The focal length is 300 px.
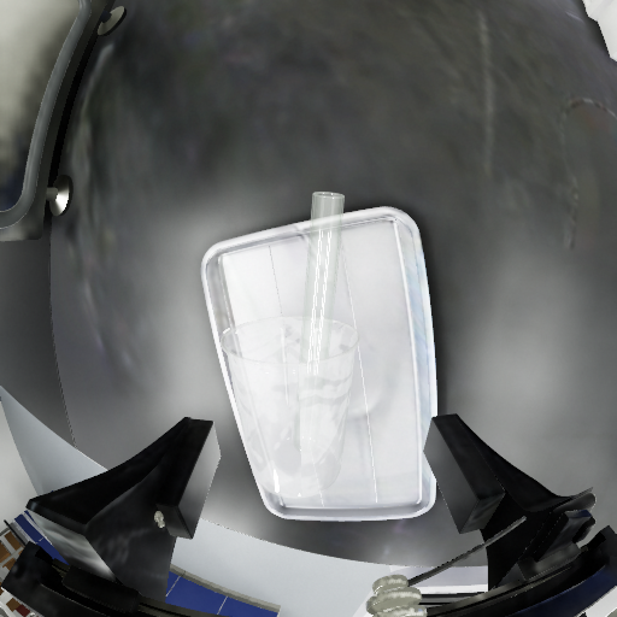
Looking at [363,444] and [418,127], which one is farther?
[363,444]

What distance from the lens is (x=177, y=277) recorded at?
0.225m

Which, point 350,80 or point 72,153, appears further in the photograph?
point 72,153

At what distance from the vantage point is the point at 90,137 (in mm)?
225

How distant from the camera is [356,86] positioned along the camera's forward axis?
0.170 m

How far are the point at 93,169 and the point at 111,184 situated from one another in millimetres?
41

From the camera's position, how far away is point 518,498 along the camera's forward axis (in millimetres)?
60

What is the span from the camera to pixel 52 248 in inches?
10.28

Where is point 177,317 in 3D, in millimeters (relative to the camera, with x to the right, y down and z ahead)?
(-107, 7, 231)

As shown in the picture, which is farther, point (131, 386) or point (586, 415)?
point (131, 386)

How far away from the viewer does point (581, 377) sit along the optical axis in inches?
6.55

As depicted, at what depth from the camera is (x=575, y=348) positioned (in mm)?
165

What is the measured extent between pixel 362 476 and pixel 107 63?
503 mm

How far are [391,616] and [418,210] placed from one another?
0.644 ft

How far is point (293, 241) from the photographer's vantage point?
19.8cm

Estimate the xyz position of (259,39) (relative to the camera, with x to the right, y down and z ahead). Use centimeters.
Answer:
(-4.0, -22.2, 17.5)

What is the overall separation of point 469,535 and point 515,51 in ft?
1.436
